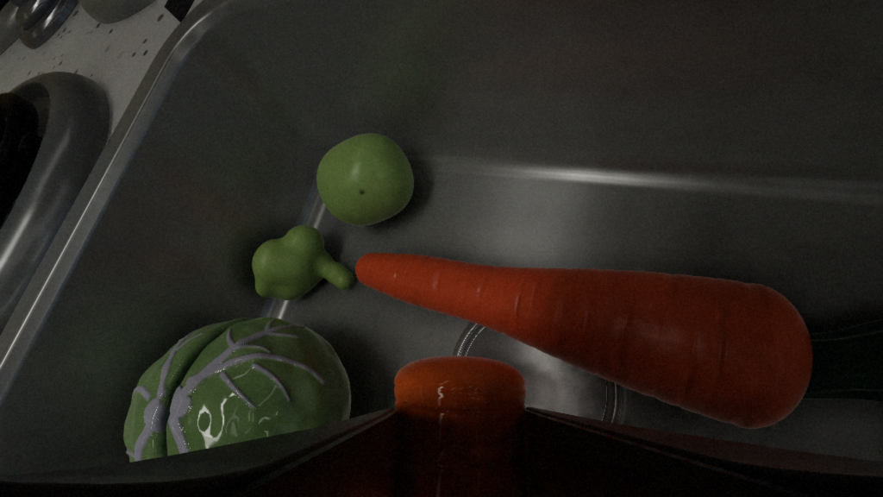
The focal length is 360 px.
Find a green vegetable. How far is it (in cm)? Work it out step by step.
Pixel: (296, 261)
Edge pixels: (293, 227), (306, 292)
Span in pixels = sqrt((306 - 293)**2 + (292 - 227)**2) = 66 px
True span ~ 2.7 cm
Depth = focal length * true span / span in pixels = 360 * 2.7 / 66 = 14.7 cm
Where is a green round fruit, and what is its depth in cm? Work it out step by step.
Pixel: (378, 190)
Edge pixels: (322, 201), (407, 159)
Span in pixels = sqrt((407 - 322)**2 + (201 - 159)**2) = 95 px
True span ~ 3.5 cm
Depth = focal length * true span / span in pixels = 360 * 3.5 / 95 = 13.3 cm
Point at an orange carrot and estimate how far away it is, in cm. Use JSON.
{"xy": [697, 335], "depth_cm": 7.0}
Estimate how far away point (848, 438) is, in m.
0.08
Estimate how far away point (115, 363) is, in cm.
11.4
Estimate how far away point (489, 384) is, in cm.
7.2
